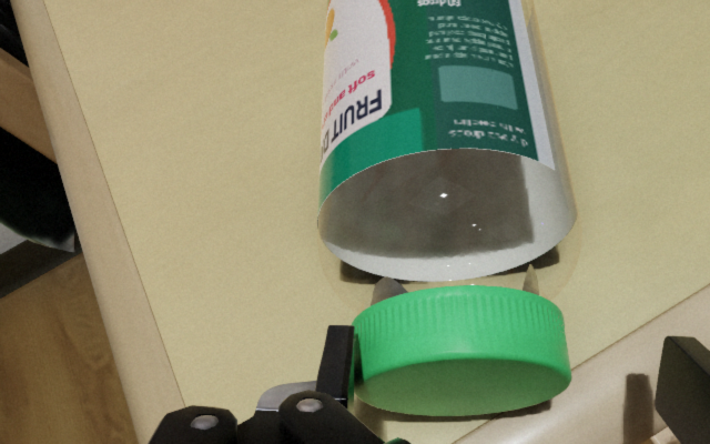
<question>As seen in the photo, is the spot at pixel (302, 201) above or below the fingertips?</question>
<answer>In the photo, the spot at pixel (302, 201) is above the fingertips.</answer>
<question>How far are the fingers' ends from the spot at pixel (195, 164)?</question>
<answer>approx 6.8 inches</answer>
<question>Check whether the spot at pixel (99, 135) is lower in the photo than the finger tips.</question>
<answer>No.</answer>
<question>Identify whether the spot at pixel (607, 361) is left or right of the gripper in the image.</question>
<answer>Right, no doubt.</answer>
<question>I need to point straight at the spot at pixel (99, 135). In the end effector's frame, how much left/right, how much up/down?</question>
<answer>The in-plane displacement from the gripper axis to the spot at pixel (99, 135) amounts to 7.0 inches left and 1.7 inches up.</answer>
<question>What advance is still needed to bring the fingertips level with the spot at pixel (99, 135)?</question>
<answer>5.6 inches in the pointing direction.</answer>
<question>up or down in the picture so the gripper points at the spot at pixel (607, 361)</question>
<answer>Down, in the camera frame.</answer>
